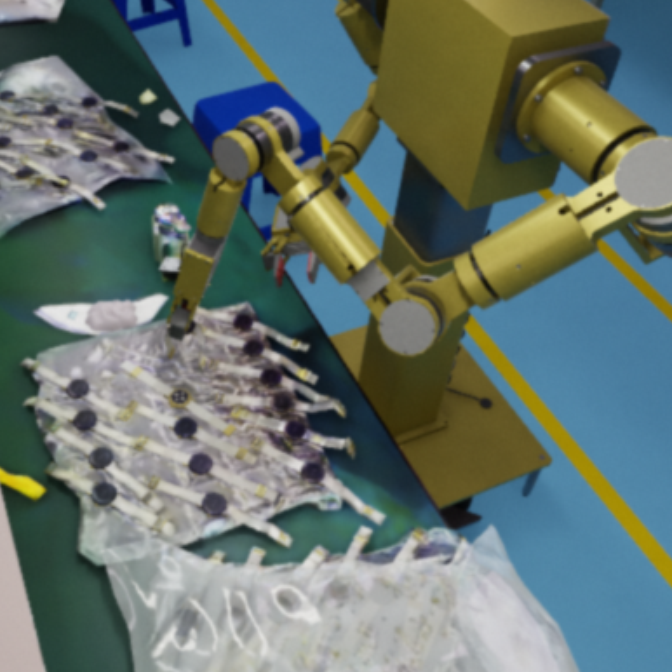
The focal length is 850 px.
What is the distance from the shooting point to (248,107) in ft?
7.821

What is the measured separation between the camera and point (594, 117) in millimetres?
1081

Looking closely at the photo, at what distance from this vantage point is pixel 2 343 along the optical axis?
1.396 metres

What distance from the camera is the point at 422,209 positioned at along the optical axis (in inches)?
57.40

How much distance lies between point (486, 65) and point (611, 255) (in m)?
1.803

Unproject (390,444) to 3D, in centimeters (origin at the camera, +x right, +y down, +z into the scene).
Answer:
(8.3, 16.6, 134.5)

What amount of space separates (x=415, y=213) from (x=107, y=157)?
0.682 metres

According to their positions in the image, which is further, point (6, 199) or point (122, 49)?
point (122, 49)

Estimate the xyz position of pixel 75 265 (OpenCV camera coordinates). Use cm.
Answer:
(-47.9, -12.9, 153.5)

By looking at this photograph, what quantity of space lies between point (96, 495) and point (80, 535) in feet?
0.193

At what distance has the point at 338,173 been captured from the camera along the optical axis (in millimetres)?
1606

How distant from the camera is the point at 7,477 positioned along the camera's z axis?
122.3cm

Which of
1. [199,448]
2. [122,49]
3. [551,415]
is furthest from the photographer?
[551,415]

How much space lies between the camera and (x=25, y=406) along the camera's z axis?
1319mm

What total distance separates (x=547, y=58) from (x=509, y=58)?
4.9cm

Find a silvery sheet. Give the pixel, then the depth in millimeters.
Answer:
[150, 169], 1719 millimeters

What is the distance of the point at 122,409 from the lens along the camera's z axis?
131.2 centimetres

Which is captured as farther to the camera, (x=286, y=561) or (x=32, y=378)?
(x=32, y=378)
